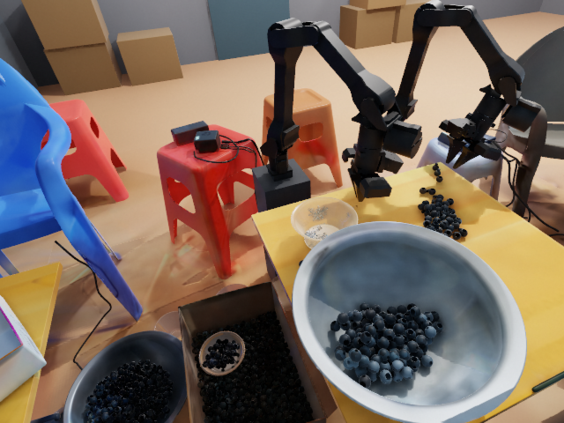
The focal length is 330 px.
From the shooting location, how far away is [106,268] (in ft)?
3.537

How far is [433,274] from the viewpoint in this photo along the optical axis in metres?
0.603

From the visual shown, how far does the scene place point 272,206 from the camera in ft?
3.209

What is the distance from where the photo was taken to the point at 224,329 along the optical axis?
3.615ft

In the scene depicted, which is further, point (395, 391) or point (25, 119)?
point (25, 119)

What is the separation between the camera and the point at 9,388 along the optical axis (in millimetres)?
545

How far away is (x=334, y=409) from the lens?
2.468ft

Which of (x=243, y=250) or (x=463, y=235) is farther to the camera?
(x=243, y=250)

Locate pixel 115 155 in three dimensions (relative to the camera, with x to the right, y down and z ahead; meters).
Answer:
(-1.002, -0.337, 2.039)

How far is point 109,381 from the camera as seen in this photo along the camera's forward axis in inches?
40.21

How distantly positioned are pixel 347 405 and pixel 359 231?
0.916 ft

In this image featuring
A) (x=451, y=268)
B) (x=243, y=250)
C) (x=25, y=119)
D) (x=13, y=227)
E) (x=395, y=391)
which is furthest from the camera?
(x=243, y=250)

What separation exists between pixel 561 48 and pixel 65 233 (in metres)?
1.934

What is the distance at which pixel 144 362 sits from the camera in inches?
41.75

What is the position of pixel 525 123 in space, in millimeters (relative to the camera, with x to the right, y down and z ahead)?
(599, -215, 792)

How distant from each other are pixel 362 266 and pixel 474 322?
8.08 inches

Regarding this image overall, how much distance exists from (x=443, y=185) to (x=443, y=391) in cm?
57.6
